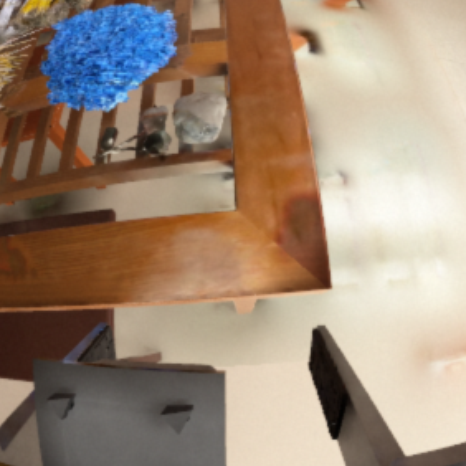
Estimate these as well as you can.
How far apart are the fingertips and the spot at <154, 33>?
about 41.7 cm
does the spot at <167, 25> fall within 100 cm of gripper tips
yes
